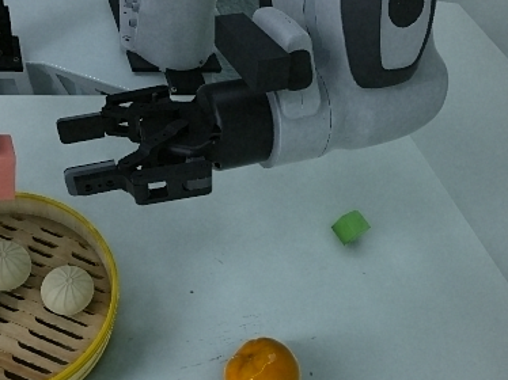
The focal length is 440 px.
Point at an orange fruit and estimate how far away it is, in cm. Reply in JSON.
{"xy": [256, 376], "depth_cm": 43.9}
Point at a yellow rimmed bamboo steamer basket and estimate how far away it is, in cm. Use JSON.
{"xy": [52, 215], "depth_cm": 50.6}
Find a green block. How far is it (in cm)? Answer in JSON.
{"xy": [344, 224], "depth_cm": 64.8}
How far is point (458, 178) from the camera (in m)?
0.852
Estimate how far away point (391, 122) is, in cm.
38.3
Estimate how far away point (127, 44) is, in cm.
77.4
